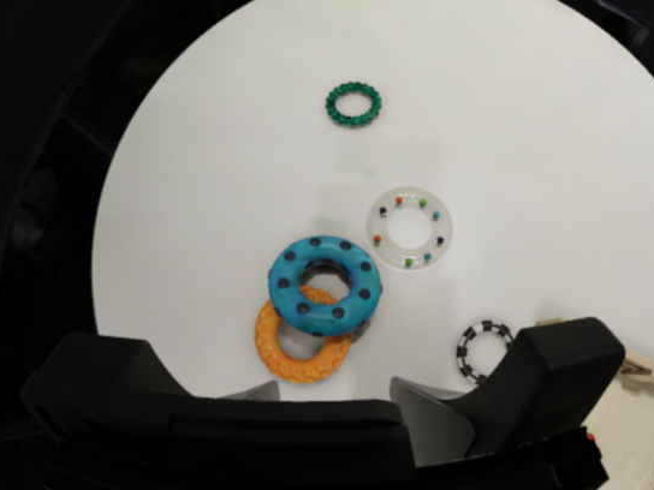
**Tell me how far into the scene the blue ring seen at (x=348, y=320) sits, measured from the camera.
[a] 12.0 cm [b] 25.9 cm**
b

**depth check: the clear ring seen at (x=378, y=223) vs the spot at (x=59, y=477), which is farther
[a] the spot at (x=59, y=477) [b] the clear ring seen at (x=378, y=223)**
b

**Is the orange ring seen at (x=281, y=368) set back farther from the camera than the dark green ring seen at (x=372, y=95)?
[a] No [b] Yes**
a

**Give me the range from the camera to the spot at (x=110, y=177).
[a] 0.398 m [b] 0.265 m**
a

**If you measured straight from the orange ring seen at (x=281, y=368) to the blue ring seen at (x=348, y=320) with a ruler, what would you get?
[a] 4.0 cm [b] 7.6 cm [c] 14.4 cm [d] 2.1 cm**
b

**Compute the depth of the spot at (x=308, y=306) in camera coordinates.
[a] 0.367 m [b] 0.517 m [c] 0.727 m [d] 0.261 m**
d

